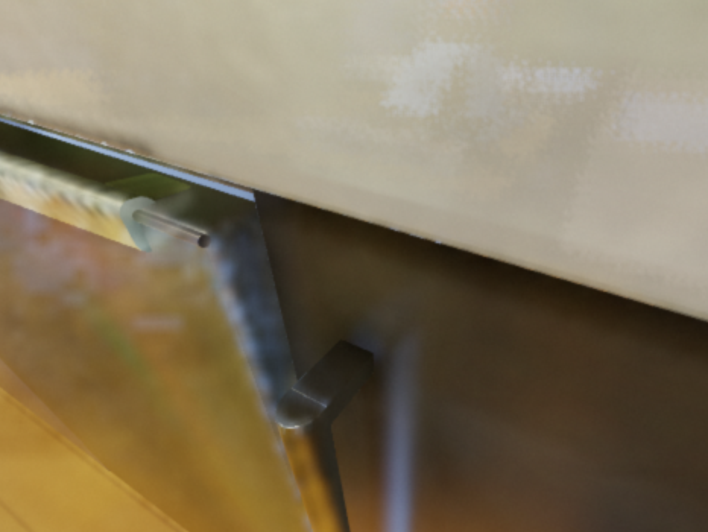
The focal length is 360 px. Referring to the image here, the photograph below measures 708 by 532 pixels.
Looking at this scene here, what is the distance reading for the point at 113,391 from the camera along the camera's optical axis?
0.318m

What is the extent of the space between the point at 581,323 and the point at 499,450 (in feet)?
0.198

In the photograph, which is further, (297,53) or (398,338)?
(398,338)

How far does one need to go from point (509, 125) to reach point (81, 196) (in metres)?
0.133

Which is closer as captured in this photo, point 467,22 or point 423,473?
point 467,22

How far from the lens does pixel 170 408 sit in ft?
0.811

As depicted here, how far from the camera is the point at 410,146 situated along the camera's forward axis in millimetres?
58

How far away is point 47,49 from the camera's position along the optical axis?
10.8 centimetres

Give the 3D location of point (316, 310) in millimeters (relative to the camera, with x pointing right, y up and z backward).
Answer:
(-9, -17, -131)

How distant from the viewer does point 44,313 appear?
0.292 metres

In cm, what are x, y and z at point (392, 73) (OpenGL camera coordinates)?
(0.7, 2.7, -5.4)

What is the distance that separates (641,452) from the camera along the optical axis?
0.075 metres

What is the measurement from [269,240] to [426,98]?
0.084 metres

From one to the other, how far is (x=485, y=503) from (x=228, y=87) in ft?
0.502

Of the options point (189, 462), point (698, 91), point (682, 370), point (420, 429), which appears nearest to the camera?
point (698, 91)

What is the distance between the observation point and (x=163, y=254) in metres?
0.135

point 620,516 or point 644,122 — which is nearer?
point 644,122

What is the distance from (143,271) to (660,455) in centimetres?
17.3

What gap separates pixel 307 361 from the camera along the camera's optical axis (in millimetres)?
152

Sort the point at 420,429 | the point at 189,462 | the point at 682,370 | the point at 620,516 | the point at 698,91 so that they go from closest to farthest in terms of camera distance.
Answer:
the point at 698,91 < the point at 682,370 < the point at 620,516 < the point at 420,429 < the point at 189,462

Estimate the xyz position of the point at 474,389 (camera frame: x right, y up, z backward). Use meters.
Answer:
(0.038, -0.038, -0.101)

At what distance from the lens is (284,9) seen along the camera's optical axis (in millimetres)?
61
